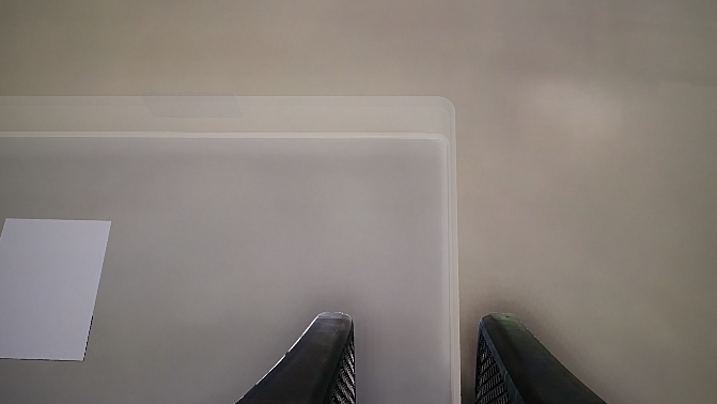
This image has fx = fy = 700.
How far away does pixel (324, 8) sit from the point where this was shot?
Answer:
7.0 inches
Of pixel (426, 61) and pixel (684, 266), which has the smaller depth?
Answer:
Pixel (684, 266)
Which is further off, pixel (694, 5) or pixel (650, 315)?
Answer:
Pixel (694, 5)
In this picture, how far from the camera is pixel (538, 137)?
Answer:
6.2 inches
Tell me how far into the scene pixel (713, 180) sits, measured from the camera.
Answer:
5.9 inches
